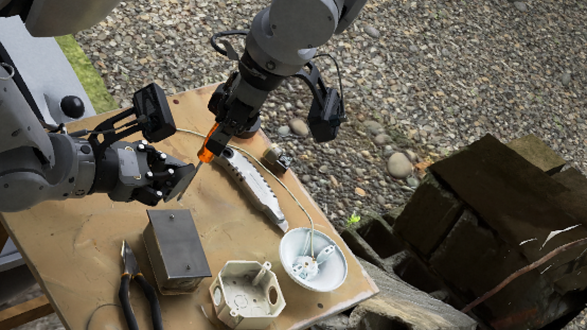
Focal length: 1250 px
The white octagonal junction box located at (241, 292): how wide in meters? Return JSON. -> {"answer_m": 0.10}
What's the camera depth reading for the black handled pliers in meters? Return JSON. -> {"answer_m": 1.64}
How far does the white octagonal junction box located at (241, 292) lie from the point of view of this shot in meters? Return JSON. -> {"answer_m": 1.72}
